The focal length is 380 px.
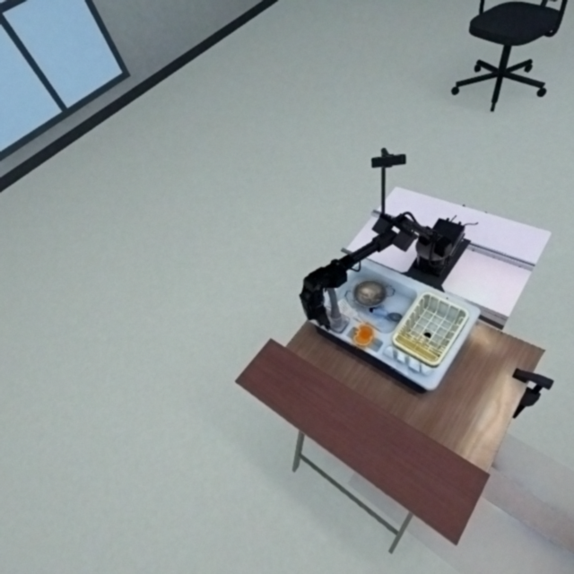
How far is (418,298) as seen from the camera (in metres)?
1.05

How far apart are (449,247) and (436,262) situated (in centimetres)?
6.6

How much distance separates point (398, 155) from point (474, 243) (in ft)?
1.50

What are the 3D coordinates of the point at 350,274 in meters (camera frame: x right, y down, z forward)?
(0.193, -0.037, 1.164)

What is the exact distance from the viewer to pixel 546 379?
0.91 m

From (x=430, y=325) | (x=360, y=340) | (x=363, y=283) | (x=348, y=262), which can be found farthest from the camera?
(x=363, y=283)

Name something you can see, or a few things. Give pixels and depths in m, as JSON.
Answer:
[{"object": "yellow dish rack", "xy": [429, 356], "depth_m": 0.978}, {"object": "metal colander", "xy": [369, 291], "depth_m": 1.159}, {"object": "orange pumpkin", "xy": [368, 334], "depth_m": 0.996}]

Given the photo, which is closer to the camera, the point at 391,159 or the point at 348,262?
the point at 348,262

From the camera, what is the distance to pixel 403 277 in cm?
110.8

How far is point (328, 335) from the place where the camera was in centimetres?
108.8

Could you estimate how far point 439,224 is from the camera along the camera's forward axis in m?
1.25

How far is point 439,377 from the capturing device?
36.23 inches

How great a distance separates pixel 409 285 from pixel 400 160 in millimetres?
343

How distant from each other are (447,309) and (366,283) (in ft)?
0.78

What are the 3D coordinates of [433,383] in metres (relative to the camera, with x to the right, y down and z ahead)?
(0.352, 0.231, 0.915)

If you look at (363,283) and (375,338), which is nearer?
(375,338)

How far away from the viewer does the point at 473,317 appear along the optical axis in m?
0.99

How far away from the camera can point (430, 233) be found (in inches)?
42.15
